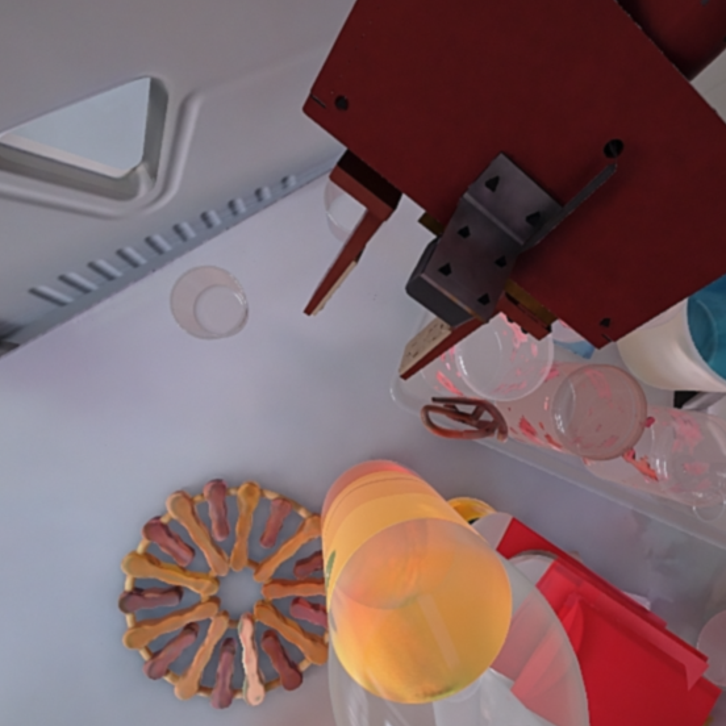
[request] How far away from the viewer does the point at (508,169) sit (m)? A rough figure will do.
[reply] 0.15 m
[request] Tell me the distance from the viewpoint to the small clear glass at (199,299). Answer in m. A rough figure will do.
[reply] 0.34 m
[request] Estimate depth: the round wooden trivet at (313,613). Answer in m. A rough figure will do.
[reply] 0.35 m
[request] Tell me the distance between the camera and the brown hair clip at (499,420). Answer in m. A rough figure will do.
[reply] 0.33 m
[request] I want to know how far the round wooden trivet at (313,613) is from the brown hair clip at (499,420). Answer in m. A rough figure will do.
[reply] 0.20 m
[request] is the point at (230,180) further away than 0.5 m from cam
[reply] nope
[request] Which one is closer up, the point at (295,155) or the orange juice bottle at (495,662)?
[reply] the orange juice bottle at (495,662)
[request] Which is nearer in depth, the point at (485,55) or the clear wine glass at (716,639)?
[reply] the point at (485,55)
